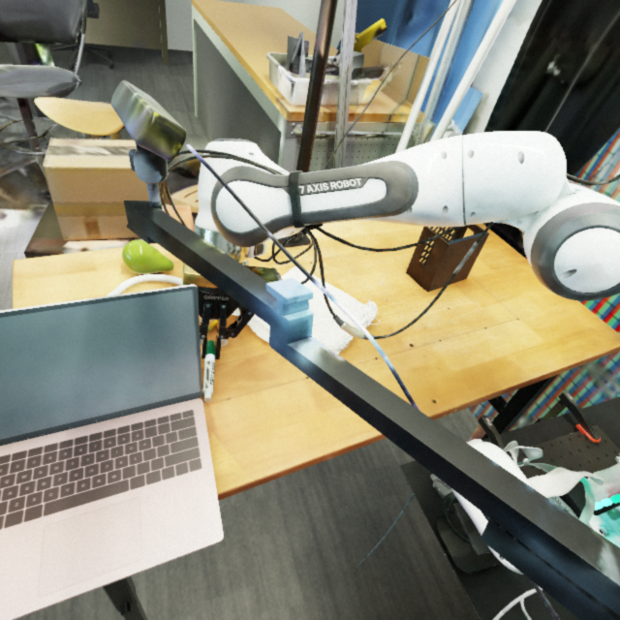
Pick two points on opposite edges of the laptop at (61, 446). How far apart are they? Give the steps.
Physical span ≈ 33.3 cm
Edge pixels: (46, 304), (77, 596)
Span in the image = √((77 - 46)² + (596 - 304)²) = 294 px
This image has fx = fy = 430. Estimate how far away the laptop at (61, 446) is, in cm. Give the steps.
Distance from the camera = focal length × physical span / span in the image = 430 × 33.3 / 294 = 48.7 cm
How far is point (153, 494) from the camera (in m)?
0.56
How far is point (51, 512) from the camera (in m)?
0.53
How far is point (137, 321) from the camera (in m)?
0.56
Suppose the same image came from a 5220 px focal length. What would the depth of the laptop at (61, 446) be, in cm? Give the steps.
Distance from the camera = focal length × physical span / span in the image = 5220 × 33.3 / 294 = 591.2 cm
